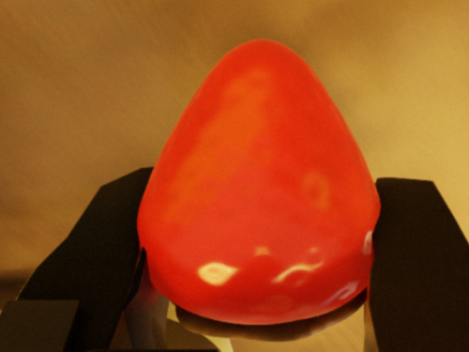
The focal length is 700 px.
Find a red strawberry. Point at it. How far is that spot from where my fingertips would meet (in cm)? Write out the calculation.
Where the fingertips would meet: at (266, 194), depth ≈ 13.3 cm
Red strawberry: at (209, 225), depth ≈ 10.0 cm
Ahead = object depth - fingertip depth = 10.0 - 13.3 = -3.3 cm
Right of the fingertips ≈ -0.6 cm
Down from the fingertips ≈ 0.2 cm
Distance = √(ahead² + right² + down²) = √((-3.3)² + (-0.6)² + 0.2²) = 3.4 cm
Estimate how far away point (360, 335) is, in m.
0.199
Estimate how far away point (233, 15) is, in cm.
13.6
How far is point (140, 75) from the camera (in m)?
0.144
